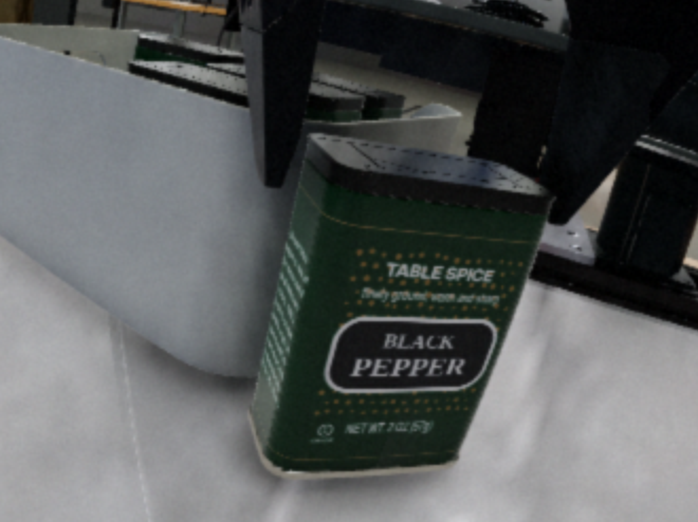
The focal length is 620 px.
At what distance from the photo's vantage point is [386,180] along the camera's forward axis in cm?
12.3

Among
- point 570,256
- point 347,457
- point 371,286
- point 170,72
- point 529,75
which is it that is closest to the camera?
point 371,286

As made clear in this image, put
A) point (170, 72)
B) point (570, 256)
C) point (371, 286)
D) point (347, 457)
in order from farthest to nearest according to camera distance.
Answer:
point (570, 256) → point (170, 72) → point (347, 457) → point (371, 286)

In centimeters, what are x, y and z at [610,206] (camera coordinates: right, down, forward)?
(15.4, -2.9, 33.9)

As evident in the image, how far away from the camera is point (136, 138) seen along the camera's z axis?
16.6 cm

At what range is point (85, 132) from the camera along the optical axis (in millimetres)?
177

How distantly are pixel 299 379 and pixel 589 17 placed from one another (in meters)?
0.121

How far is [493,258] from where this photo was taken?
14.0 cm

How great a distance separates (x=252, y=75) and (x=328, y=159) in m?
0.024

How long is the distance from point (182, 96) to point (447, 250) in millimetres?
79

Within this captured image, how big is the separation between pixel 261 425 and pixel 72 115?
11.3cm

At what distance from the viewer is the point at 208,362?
0.180 metres

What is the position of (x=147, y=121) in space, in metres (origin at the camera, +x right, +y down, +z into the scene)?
(-0.056, -0.039, 0.162)

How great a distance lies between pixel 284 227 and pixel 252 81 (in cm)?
4.8

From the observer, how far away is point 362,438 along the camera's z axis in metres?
0.152

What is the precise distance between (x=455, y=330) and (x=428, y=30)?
64.5cm

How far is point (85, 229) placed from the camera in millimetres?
190

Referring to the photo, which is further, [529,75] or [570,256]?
[529,75]

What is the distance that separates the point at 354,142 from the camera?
0.145 meters

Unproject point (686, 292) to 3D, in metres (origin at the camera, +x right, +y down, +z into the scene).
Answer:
(0.189, 0.021, 0.311)

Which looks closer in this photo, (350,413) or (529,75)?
(350,413)

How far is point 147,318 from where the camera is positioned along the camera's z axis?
0.608ft

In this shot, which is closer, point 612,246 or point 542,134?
point 612,246
